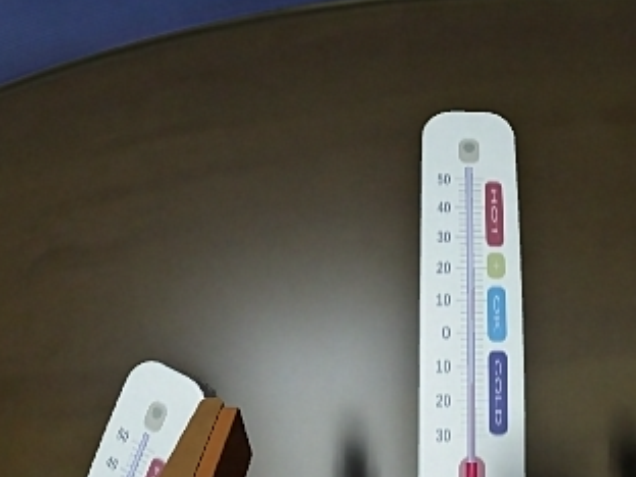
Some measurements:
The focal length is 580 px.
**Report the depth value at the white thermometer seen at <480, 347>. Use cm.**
approximately 16.0 cm

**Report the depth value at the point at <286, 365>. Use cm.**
approximately 17.8 cm

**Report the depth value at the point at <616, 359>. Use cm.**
approximately 15.8 cm

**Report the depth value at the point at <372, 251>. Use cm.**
approximately 18.6 cm

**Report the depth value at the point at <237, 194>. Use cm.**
approximately 20.4 cm

